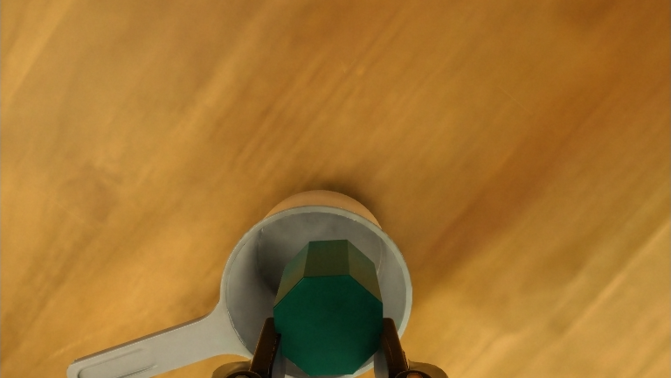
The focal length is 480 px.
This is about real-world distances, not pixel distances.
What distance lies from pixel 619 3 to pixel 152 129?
0.25m

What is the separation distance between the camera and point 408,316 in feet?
0.71

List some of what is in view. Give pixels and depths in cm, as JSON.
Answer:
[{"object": "green block", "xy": [324, 275], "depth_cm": 16.0}]

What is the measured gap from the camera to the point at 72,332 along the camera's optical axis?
0.28 meters

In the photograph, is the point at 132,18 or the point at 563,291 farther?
the point at 563,291

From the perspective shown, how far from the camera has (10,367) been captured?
0.946 feet

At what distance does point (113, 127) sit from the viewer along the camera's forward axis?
0.845ft

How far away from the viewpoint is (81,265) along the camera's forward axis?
0.27 metres

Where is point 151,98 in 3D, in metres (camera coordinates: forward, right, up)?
(0.254, -0.098, 0.048)

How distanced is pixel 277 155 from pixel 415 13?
0.10 meters

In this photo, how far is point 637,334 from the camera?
28.3 cm

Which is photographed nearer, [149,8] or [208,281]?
[149,8]

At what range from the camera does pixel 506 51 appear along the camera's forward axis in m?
0.25

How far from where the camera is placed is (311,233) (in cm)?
26.8

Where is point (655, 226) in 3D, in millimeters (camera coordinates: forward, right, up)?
(269, 181, -21)

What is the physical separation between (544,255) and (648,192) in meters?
0.07

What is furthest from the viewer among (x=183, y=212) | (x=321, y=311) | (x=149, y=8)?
(x=183, y=212)

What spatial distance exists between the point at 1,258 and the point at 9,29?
0.13m
